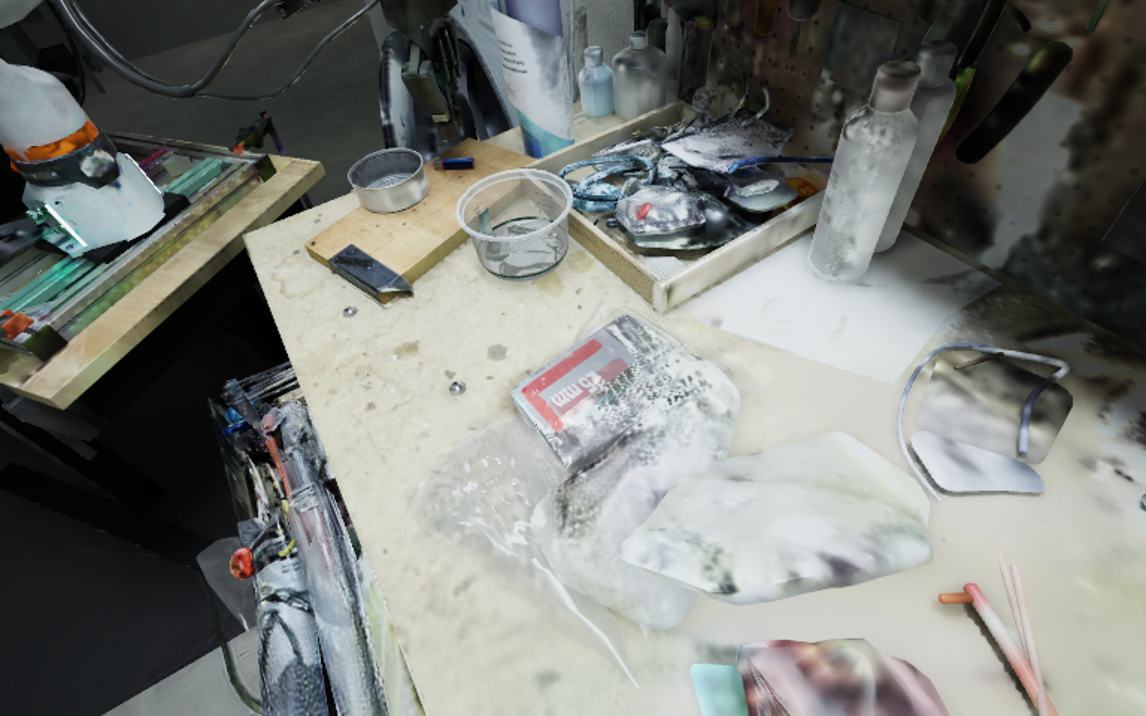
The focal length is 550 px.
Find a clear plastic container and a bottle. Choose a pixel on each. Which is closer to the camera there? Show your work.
Clear plastic container: pixel (520, 257), depth ≈ 53.6 cm
Bottle: pixel (860, 206), depth ≈ 45.5 cm
Compare the depths: 45.5 < 53.6
Closer to the camera: bottle
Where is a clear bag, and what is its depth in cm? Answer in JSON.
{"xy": [564, 525], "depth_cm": 37.6}
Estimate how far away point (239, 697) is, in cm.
117.4
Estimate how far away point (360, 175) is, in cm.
65.6
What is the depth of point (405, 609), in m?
0.37
